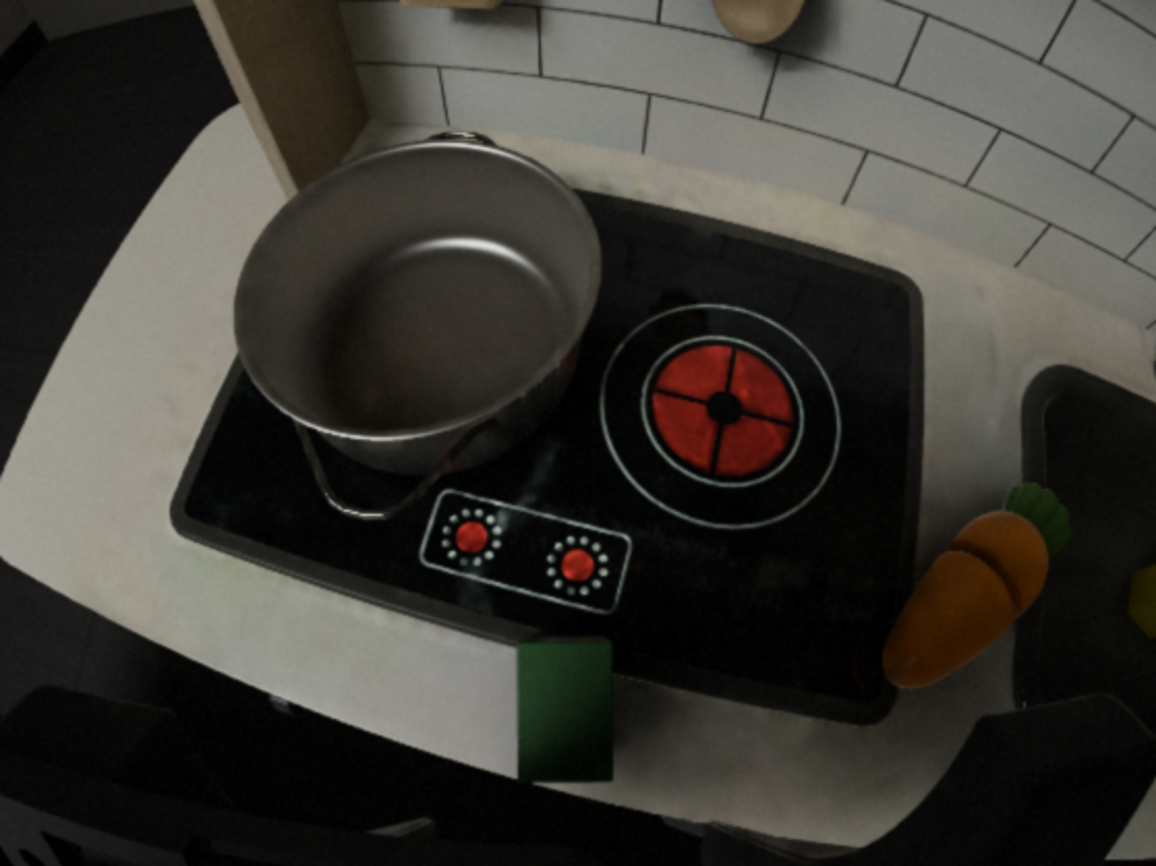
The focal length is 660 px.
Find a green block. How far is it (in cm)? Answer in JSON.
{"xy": [547, 709], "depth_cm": 16.7}
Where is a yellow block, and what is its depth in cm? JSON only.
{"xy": [1154, 599], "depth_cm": 24.1}
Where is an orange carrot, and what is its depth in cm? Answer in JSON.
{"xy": [958, 612], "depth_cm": 17.8}
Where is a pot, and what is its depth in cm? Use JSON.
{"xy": [442, 257], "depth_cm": 26.1}
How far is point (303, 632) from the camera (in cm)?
21.5
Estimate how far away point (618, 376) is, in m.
0.241
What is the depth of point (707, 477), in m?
0.226
